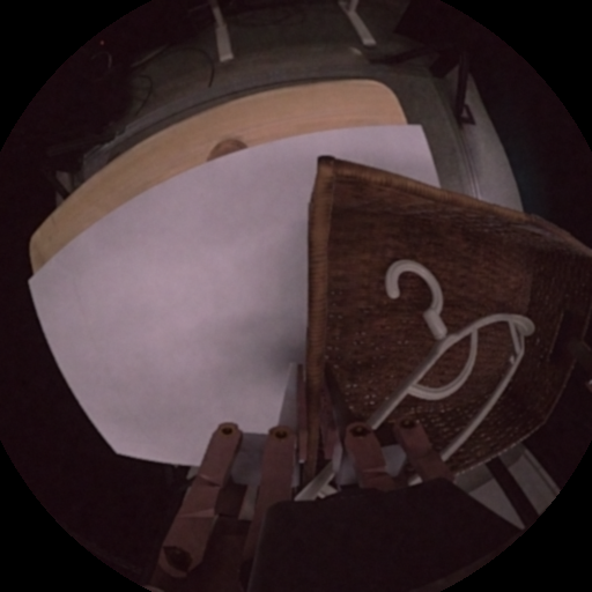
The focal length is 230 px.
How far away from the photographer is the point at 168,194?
22.9 centimetres

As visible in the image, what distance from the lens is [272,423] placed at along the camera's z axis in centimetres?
31.5

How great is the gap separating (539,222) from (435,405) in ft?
0.918

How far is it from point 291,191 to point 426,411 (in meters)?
0.342

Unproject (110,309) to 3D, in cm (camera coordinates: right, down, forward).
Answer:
(-28.6, 2.0, 26.7)

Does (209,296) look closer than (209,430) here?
Yes

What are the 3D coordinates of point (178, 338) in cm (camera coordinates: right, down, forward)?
(-16.0, 5.7, 27.7)

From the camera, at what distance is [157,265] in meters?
0.252

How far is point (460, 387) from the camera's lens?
25.4cm

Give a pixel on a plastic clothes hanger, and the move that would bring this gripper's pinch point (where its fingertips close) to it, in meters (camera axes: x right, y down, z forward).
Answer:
(412, 387), offset (0.082, 0.022, 0.022)

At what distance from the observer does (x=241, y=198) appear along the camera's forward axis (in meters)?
0.233

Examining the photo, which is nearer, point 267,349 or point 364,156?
point 364,156

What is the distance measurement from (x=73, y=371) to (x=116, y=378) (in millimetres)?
163

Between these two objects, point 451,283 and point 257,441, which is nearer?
point 257,441

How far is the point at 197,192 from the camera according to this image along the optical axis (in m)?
0.230

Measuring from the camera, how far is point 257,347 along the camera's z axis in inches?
11.00

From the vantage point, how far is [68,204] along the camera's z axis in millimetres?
235

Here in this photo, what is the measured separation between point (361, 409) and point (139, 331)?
0.326 m
